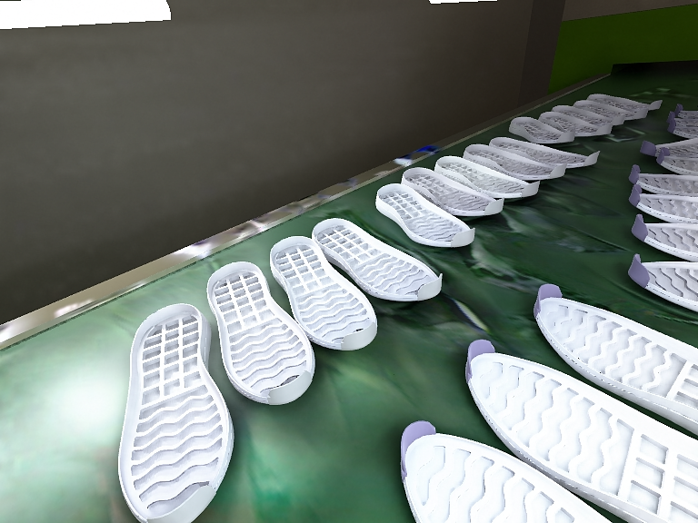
Prompt: I want to know how far the spot at (x=422, y=267) is from the camera. Tell me briefly.
Response: It's about 406 mm away.

Prompt: Could you estimate how far the sole near (x=357, y=254) is from the camera? Tell me briefly.
Response: 442 mm from the camera.

Prompt: So how far is the spot at (x=182, y=427) from the spot at (x=493, y=192)? Tell me briefly.
Response: Just about 541 mm.

Prompt: Can you tell how far the spot at (x=129, y=490) is from the camera? Tell me briefly.
Response: 225 mm or so.

Prompt: What's the additional depth of the spot at (x=493, y=192) compared with the spot at (x=437, y=386)? Tell me briefly.
Response: Estimated 280 mm.

Prompt: The spot at (x=246, y=276) closer than 200 mm to the lens? Yes or no?
Response: no

Prompt: How far do you reckon the spot at (x=129, y=490) is from the sole near (x=357, y=254)? Tell me briefly.
Response: I'd say 318 mm.

Prompt: Along the viewing direction, how far away is the spot at (x=19, y=417)? Tell me briefly.
Response: Close to 299 mm.

